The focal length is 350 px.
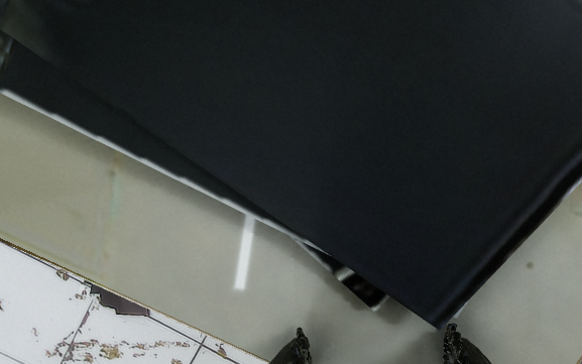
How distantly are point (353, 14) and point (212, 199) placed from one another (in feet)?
0.19

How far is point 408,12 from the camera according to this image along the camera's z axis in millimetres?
63

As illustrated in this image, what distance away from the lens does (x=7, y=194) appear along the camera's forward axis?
11.3 centimetres

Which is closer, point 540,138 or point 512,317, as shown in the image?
point 540,138

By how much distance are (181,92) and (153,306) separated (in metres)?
0.06

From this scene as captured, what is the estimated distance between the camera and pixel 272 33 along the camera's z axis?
0.07m

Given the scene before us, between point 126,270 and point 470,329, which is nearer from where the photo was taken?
point 470,329

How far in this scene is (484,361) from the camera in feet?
0.23

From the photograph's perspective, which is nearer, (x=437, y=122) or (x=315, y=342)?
(x=437, y=122)

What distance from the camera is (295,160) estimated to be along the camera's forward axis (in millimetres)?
76

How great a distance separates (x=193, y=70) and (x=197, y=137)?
0.55 inches

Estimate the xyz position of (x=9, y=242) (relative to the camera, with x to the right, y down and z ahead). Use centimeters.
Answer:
(-7.2, 1.6, 11.7)

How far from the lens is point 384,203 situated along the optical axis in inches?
2.88

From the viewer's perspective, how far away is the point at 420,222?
72 mm

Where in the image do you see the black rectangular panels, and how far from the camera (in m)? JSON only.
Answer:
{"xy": [235, 42], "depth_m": 0.074}

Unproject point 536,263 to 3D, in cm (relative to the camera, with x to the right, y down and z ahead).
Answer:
(6.4, 2.2, 7.9)

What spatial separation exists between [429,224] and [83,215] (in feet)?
0.30

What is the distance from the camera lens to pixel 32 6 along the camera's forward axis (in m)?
0.08
